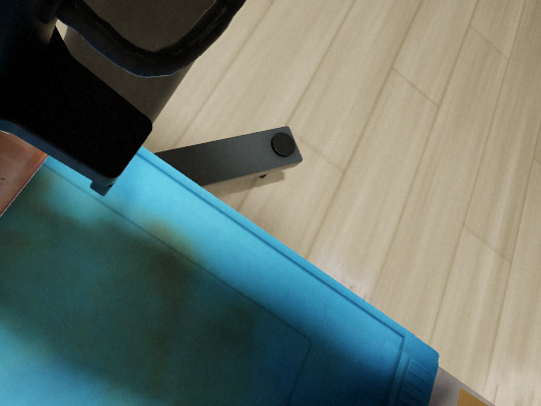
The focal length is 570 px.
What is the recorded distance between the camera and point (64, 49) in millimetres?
176

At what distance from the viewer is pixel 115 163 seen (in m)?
0.172

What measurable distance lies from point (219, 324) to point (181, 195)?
0.076m

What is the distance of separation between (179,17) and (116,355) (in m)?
0.311

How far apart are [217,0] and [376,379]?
0.869 feet

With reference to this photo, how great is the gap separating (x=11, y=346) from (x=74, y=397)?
0.037 metres

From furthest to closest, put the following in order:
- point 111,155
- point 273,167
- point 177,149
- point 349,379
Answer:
point 273,167 > point 177,149 > point 349,379 > point 111,155

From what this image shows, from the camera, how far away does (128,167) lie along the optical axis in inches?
12.41

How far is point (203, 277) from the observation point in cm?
31.5

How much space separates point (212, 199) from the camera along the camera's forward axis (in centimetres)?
33.2

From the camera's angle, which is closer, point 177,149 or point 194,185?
point 194,185

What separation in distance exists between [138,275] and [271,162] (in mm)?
929

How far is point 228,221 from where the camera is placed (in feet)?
1.096

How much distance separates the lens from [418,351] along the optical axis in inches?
14.48

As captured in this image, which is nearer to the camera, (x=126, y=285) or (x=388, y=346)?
(x=126, y=285)

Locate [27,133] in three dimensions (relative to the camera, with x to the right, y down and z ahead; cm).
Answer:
(-7.0, -2.0, 16.4)

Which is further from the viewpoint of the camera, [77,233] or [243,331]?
[243,331]

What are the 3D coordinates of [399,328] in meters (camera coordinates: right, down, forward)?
(0.083, 0.080, 0.366)

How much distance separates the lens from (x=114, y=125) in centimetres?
17.6

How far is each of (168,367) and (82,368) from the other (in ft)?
0.140

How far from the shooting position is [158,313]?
29.6 cm

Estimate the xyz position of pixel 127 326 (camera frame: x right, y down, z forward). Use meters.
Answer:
(-0.072, 0.062, 0.286)

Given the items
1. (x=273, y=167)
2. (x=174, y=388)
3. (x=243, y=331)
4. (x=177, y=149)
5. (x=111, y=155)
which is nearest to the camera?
(x=111, y=155)
